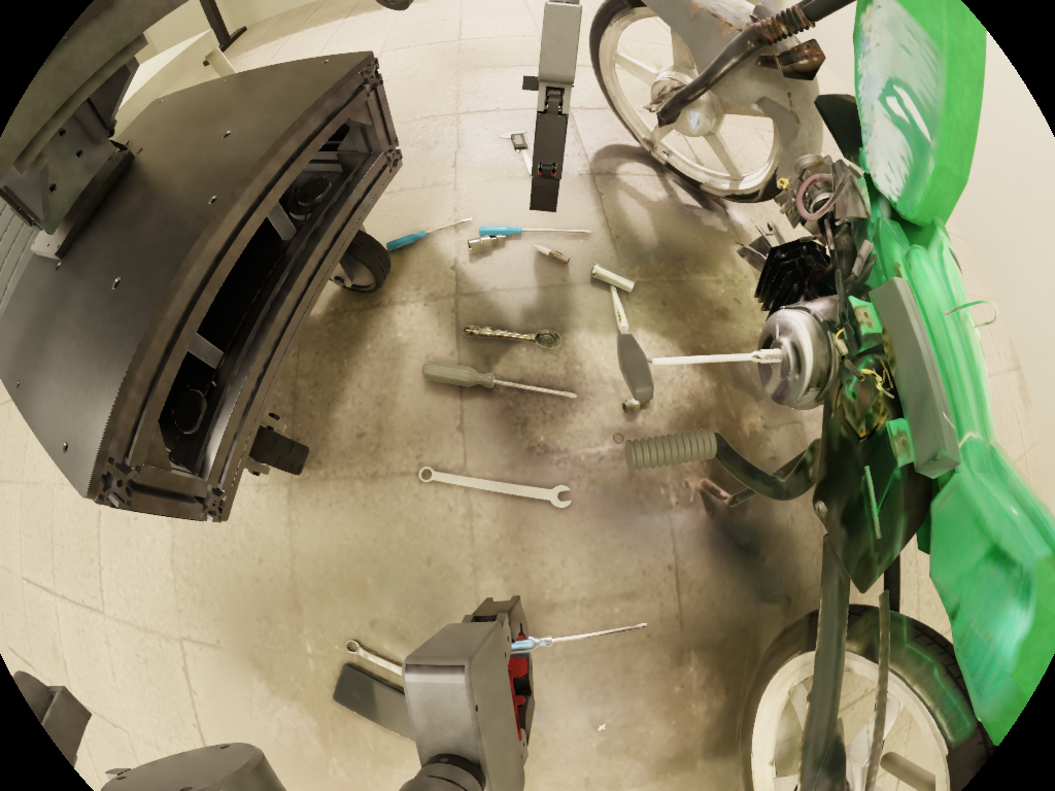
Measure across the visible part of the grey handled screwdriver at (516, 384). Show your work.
Actual span ≈ 23.7 cm
Edge pixels: (422, 368), (576, 395)
Span in the image = √((576 - 422)² + (395 - 368)²) = 156 px
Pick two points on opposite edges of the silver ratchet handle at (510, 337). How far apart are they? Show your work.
Actual span ≈ 15.4 cm
Edge pixels: (464, 335), (561, 341)
Span in the image = √((561 - 464)² + (341 - 335)²) = 97 px
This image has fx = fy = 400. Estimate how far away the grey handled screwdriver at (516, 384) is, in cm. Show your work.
Depth = focal length × actual span / span in the image = 400 × 23.7 / 156 = 60.8 cm
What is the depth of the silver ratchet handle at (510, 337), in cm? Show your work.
Depth = focal length × actual span / span in the image = 400 × 15.4 / 97 = 63.5 cm
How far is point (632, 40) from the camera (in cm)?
108.9
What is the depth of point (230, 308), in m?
0.402
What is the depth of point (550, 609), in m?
0.517
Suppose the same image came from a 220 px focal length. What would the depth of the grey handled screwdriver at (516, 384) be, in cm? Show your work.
Depth = focal length × actual span / span in the image = 220 × 23.7 / 156 = 33.4 cm
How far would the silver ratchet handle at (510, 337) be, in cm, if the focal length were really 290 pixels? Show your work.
Depth = focal length × actual span / span in the image = 290 × 15.4 / 97 = 46.0 cm
